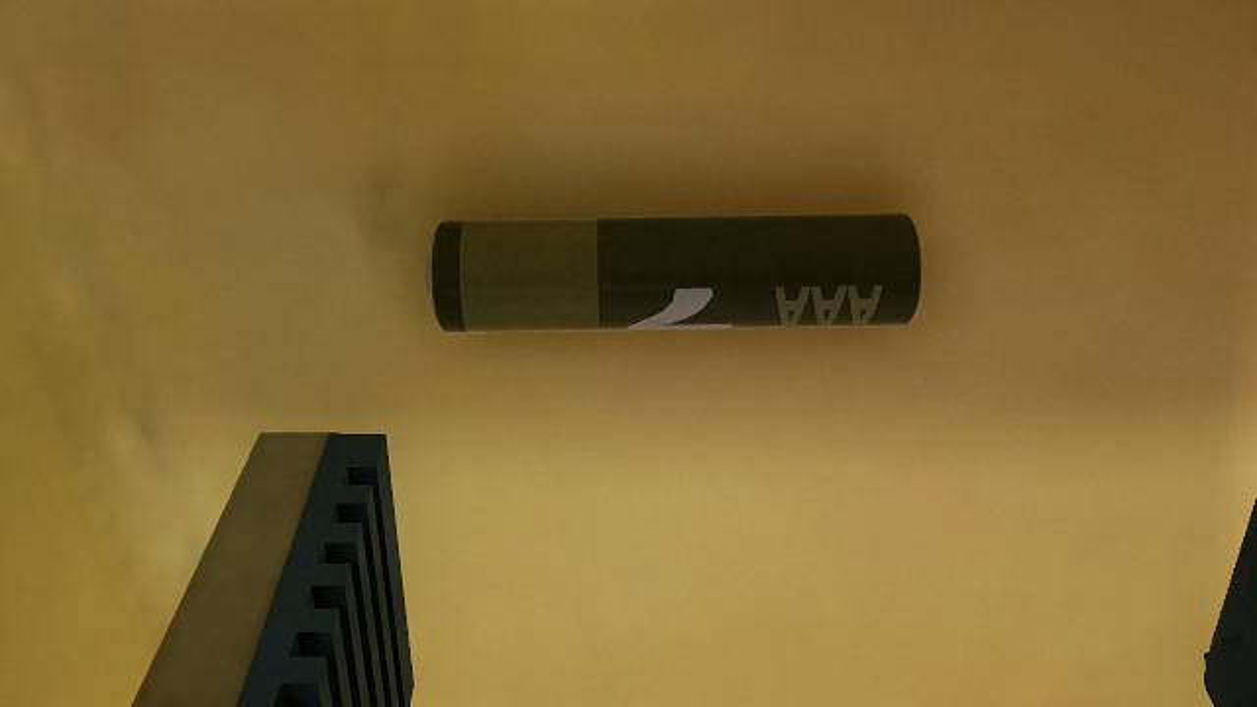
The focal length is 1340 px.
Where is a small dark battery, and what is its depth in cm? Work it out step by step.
Position in the image: (521, 275)
Edges: (424, 277), (920, 268)
Size in the image = √((920 - 424)² + (277 - 268)²) = 496 px
Real size ≈ 4.4 cm
Distance = focal length · real size / size in the image = 1340 · 4.4 / 496 = 11.9 cm
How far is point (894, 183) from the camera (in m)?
0.124
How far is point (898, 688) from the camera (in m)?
0.158
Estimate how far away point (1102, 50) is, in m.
0.118
